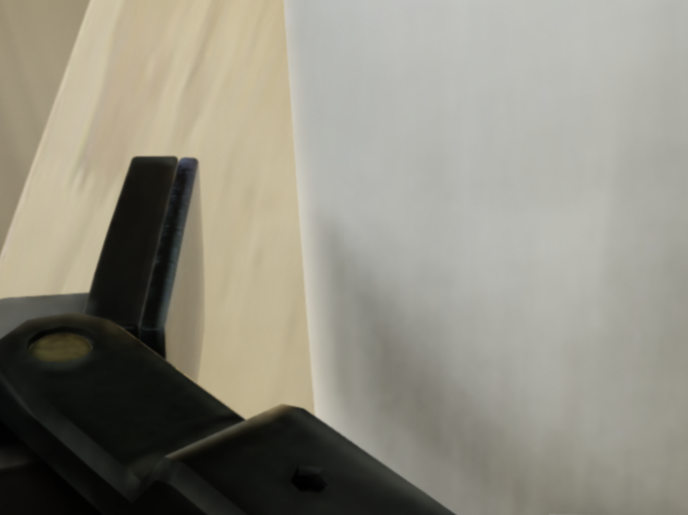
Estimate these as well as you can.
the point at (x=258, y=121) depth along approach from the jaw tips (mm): 97
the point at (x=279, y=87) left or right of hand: left
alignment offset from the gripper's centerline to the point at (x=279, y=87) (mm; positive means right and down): (-37, 25)
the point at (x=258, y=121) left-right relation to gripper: left
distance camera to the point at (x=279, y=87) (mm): 272
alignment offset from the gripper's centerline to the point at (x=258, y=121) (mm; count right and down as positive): (-41, 31)
